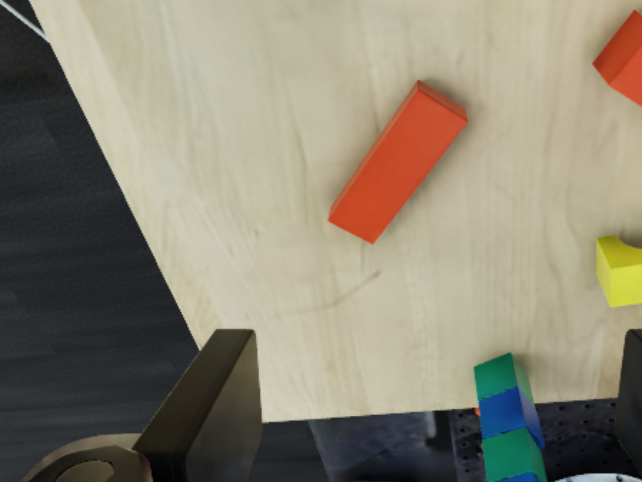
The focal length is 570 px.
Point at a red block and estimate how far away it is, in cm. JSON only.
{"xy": [372, 208], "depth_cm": 30.9}
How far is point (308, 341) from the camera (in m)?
0.393
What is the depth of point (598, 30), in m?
0.265
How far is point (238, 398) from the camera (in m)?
0.087
